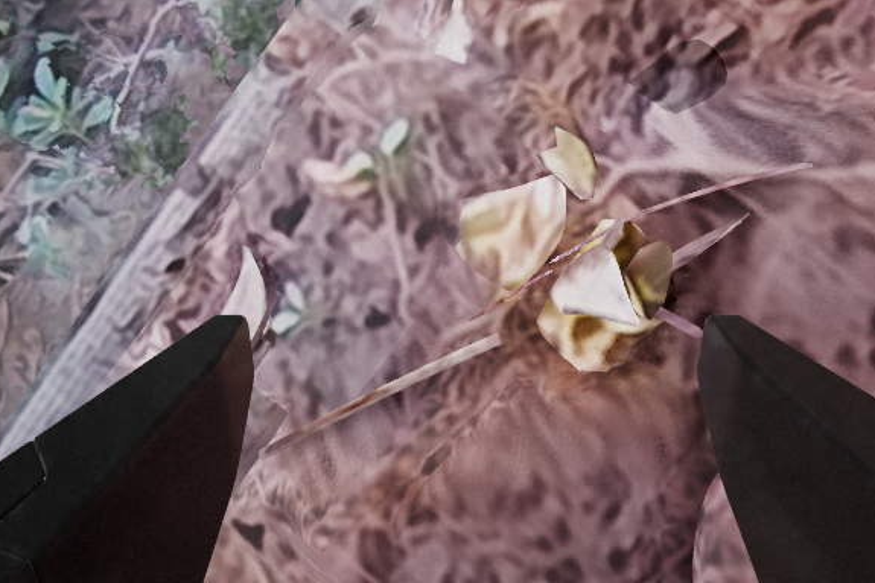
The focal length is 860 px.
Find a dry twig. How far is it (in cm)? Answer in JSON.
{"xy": [385, 391], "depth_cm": 24.9}
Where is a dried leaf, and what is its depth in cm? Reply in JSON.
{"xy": [583, 168], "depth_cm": 25.1}
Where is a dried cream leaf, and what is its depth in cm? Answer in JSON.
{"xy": [510, 251], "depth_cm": 25.2}
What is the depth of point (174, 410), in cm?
8.8
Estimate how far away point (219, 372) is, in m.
0.100
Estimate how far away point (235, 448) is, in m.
0.107
